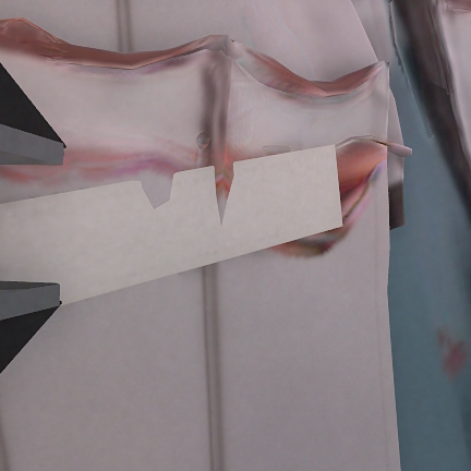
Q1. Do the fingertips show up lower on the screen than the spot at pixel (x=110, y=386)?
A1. No.

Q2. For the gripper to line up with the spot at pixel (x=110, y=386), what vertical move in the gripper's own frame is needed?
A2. Down: 56 millimeters.

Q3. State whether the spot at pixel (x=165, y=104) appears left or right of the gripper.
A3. Right.

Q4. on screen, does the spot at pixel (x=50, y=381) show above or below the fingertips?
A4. Below.

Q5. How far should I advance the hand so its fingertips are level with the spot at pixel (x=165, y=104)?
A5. 39 millimeters.

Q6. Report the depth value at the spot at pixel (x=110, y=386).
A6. 198 millimeters.

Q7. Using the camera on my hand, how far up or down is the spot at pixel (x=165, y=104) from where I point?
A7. Up: 42 millimeters.

